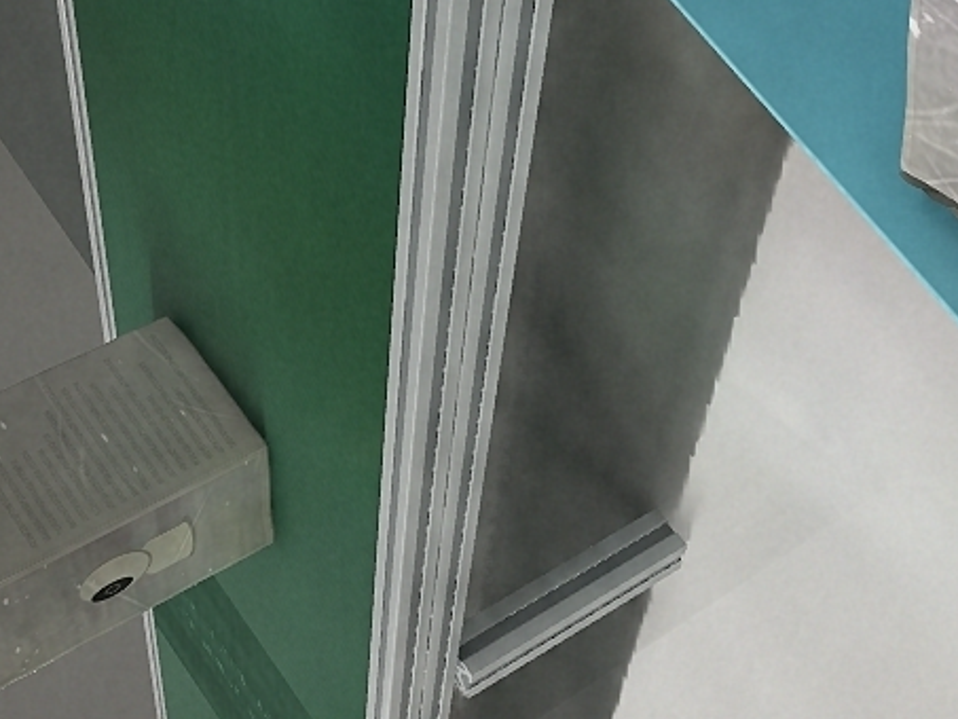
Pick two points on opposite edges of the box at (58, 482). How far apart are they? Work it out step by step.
Real size ~ 12.9 cm
Opposite edges: (8, 387), (132, 619)
Apparent size = sqrt((132 - 8)**2 + (619 - 387)**2) = 263 px
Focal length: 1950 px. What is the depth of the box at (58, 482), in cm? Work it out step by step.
Distance = focal length * real size / apparent size = 1950 * 12.9 / 263 = 95.6 cm
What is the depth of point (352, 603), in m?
0.943
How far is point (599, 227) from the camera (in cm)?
96.6
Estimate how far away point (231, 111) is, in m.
0.772
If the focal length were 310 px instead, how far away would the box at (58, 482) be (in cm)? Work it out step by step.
Distance = focal length * real size / apparent size = 310 * 12.9 / 263 = 15.2 cm
